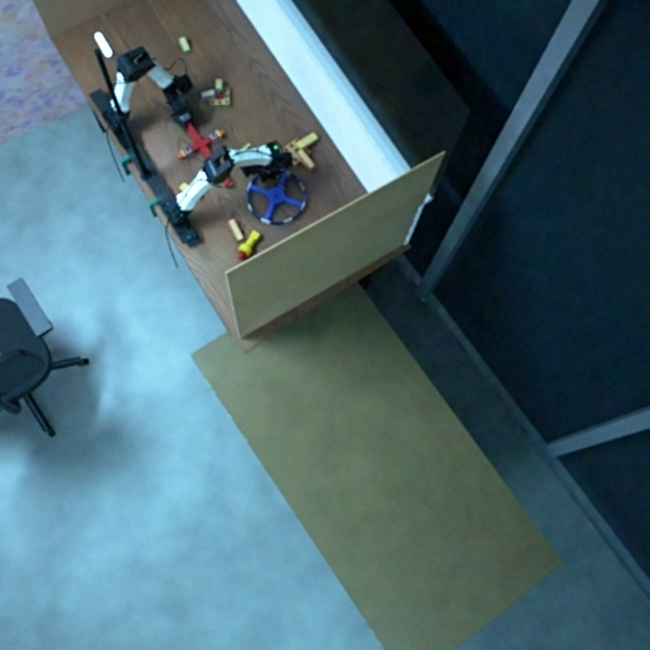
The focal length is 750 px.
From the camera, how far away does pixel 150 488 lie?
140.72 inches

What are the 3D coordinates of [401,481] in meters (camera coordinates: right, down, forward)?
(0.301, 0.615, 2.925)

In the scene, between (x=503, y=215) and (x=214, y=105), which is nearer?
(x=503, y=215)

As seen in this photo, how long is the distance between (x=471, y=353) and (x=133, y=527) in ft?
6.069

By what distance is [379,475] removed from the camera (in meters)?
2.927

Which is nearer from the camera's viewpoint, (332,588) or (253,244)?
(253,244)

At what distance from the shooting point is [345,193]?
3243mm

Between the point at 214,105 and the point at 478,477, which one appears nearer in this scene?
the point at 478,477

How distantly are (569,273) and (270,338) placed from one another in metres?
1.189

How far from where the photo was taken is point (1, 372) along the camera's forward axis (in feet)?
8.927

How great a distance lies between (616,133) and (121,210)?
8.872 ft

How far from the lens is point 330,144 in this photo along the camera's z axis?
330.4 centimetres

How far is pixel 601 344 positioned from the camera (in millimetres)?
2683

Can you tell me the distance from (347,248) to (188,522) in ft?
5.295

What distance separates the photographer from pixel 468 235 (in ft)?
10.214

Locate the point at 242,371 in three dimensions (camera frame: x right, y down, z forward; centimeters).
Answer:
(-33.4, 18.6, 301.2)

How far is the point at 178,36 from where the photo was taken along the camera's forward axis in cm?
341.5
